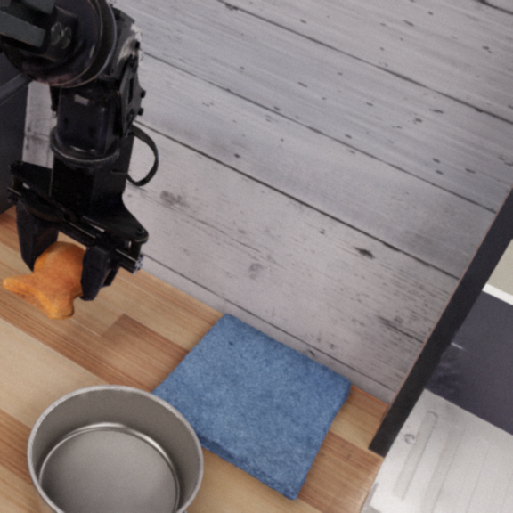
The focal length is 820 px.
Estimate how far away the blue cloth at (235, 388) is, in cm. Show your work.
Physical size ≈ 10.6 cm
Endpoints: (184, 358), (322, 441)
Size in the image = √((322 − 184)² + (441 − 358)²) = 161 px
Depth = focal length × physical size / size in the image = 820 × 10.6 / 161 = 54.0 cm
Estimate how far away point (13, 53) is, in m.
0.354
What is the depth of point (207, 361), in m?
0.562
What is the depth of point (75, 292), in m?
0.522
